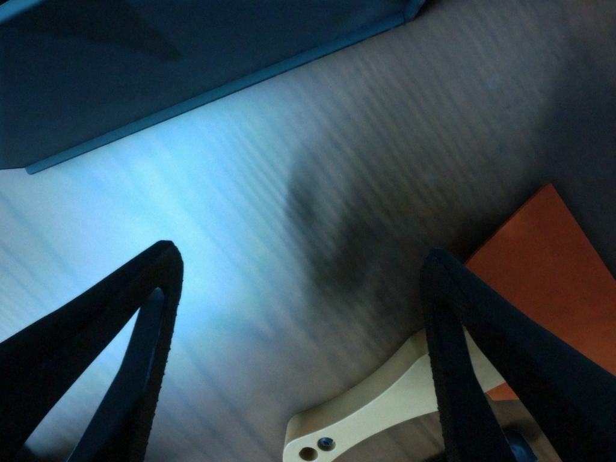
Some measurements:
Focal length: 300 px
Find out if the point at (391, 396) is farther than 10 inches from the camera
no
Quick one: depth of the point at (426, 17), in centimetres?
about 11.3 centimetres
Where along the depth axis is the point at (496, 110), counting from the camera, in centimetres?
about 12.0 centimetres
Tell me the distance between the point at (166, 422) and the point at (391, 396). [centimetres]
about 14.1 centimetres
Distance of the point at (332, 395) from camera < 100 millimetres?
no
